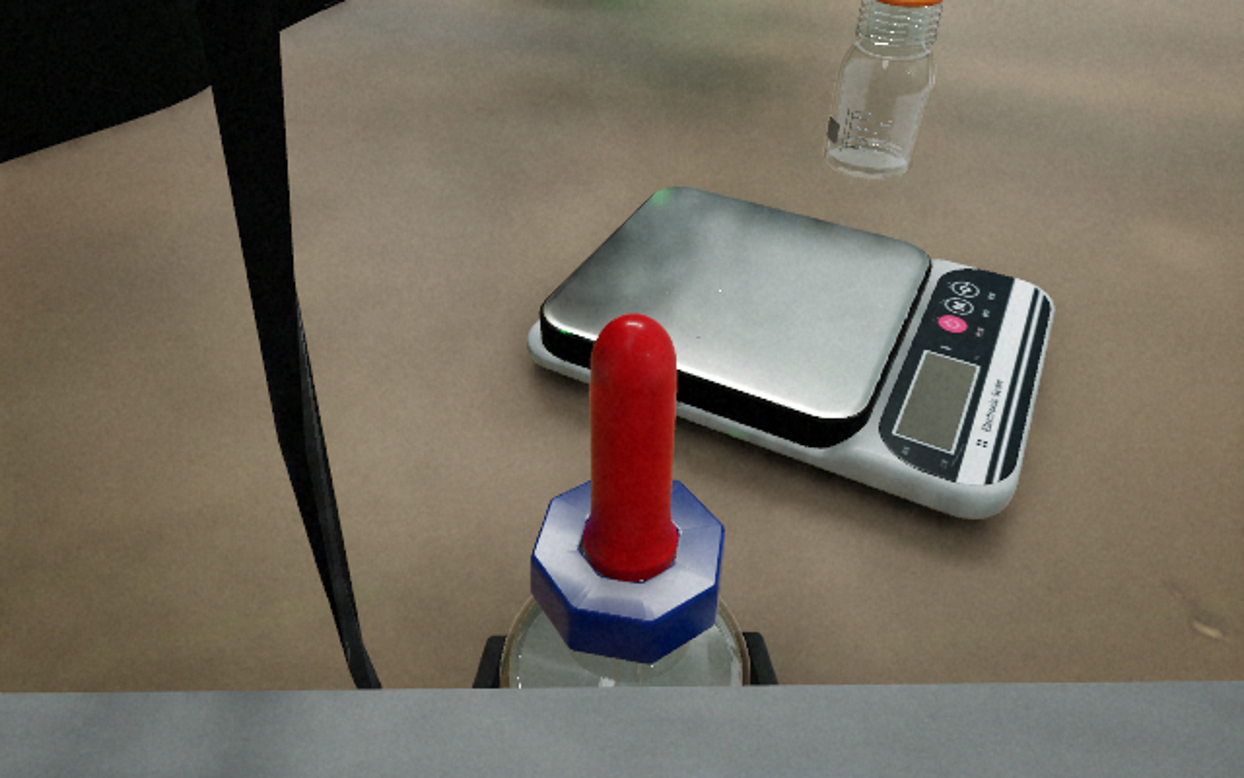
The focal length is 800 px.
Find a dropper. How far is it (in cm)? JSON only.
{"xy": [636, 483], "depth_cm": 12.8}
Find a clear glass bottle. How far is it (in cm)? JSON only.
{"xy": [893, 80], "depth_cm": 43.8}
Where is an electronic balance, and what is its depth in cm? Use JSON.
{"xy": [902, 325], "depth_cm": 32.6}
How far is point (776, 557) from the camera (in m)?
0.28
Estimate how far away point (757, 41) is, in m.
0.65
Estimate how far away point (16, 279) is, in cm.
40.3
